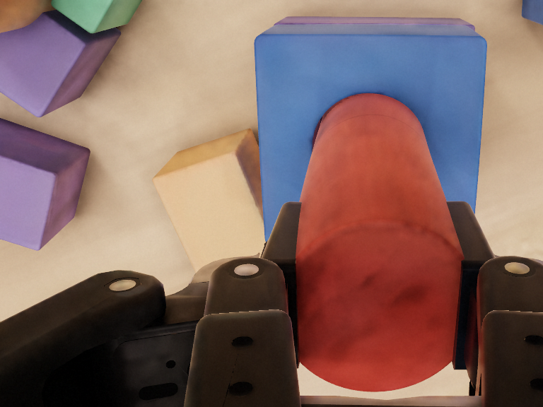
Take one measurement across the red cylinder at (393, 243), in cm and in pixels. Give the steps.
Physical span ≈ 3.1 cm
Edges: (297, 237), (461, 248)
Span in the image = √((461 − 297)² + (248 − 237)²) = 164 px
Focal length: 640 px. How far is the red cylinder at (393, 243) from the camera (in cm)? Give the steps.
Depth = focal length × physical span / span in the image = 640 × 3.1 / 164 = 12.1 cm
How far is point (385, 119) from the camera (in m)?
0.179
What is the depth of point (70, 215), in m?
0.300
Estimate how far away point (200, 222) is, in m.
0.266
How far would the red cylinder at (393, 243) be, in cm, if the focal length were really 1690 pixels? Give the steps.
Depth = focal length × physical span / span in the image = 1690 × 3.1 / 164 = 31.9 cm
